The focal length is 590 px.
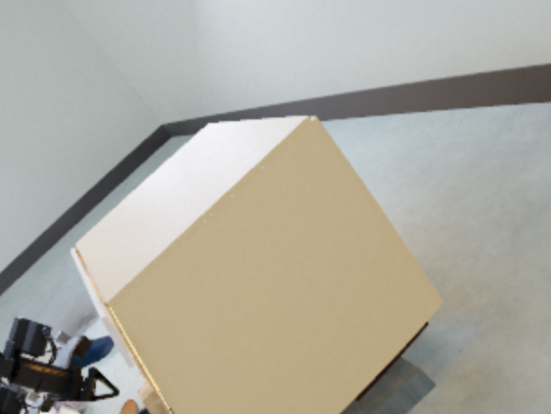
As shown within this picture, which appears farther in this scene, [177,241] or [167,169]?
[167,169]

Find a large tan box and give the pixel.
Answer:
[277, 239]

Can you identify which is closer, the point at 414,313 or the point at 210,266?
the point at 210,266

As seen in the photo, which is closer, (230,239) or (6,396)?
(230,239)

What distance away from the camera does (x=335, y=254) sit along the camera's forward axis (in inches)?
36.17

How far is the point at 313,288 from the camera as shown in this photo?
0.910 metres

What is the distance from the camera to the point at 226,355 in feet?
2.831

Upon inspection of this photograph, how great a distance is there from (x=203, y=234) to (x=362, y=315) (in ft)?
1.025

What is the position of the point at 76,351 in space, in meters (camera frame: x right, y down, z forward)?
(-0.376, 0.280, 1.053)

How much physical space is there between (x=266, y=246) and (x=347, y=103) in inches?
59.01

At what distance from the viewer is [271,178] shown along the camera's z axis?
2.819 feet

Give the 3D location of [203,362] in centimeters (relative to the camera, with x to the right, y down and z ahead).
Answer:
(-10.5, 23.2, 84.9)

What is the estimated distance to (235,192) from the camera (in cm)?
84.0

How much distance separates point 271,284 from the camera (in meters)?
0.879

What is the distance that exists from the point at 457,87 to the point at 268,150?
1.091 m

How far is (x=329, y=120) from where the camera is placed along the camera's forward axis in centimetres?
245.5

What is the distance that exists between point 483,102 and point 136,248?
123.7 cm

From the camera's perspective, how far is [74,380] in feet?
3.314
